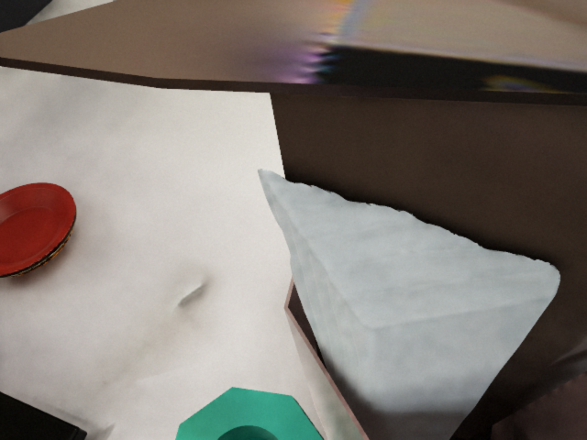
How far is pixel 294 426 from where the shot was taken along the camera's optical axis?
16.07 inches

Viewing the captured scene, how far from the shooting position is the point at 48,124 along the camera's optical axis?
95.1 cm

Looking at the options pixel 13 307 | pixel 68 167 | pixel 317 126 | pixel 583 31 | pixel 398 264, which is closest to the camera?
pixel 583 31

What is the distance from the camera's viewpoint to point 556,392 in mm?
517

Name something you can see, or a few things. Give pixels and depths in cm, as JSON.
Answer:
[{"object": "pale blue-grey sheet", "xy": [353, 271], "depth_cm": 24.9}]

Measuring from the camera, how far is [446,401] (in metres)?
0.38

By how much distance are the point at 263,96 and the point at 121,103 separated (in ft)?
0.88

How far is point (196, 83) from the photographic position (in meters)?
0.15

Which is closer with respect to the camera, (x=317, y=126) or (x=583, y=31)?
(x=583, y=31)

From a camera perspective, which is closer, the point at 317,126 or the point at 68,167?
the point at 317,126

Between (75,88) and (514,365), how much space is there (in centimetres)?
93.1

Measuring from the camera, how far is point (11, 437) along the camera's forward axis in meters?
0.60

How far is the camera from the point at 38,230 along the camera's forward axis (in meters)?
0.78

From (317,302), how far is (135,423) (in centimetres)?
43.4

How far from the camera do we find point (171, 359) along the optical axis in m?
0.67

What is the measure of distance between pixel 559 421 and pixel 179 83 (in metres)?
0.51

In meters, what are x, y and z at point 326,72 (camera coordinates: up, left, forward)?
(0.042, -0.009, 0.147)

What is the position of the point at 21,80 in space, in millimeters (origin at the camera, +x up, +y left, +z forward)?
(279, 543, 1032)
